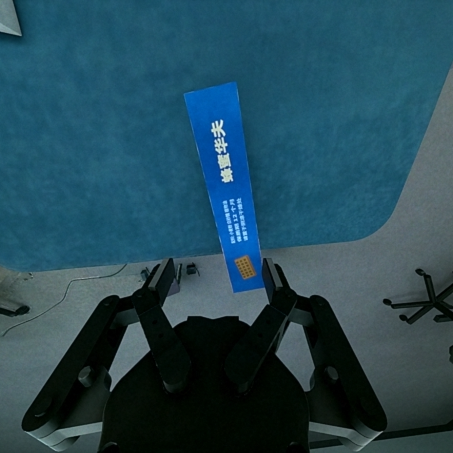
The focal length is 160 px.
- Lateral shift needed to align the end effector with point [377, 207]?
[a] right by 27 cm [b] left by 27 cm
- a
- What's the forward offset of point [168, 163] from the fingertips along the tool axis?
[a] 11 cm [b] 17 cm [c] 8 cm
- a
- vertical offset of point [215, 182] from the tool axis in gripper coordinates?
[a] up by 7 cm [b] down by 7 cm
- a
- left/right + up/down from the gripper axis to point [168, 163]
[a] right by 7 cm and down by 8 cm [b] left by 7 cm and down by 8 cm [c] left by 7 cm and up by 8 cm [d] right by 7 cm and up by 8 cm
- c
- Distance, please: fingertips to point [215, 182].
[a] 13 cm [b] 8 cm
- b
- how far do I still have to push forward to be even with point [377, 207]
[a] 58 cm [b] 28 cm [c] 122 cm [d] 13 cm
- d
